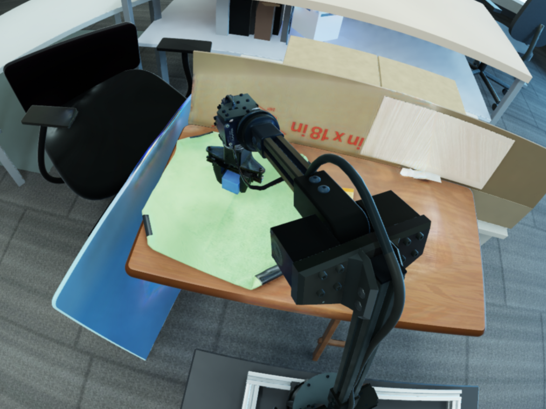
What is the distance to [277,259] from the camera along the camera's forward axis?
23.4cm

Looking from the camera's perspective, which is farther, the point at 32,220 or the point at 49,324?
the point at 32,220

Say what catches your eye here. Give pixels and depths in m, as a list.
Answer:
- flattened carton [420,128]: 0.620 m

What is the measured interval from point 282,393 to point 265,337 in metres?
0.68

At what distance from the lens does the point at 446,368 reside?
1133mm

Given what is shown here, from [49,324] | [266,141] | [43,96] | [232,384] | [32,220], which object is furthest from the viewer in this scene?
[32,220]

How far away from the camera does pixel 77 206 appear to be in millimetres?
1333

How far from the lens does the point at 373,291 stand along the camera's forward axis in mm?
197

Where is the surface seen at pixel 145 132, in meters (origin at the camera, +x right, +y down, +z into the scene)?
(-0.395, -0.227, 1.011)

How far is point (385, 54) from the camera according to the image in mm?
1390

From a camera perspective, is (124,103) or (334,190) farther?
(124,103)

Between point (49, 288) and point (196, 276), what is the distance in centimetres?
98.7

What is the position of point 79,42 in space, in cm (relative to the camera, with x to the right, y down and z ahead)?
(-63.9, -55.1, 94.6)

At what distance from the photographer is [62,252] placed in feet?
3.98

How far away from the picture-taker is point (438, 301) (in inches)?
21.36

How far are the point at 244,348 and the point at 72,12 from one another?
1500 mm

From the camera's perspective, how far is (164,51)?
154.0 centimetres

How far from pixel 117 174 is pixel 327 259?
86.9 cm
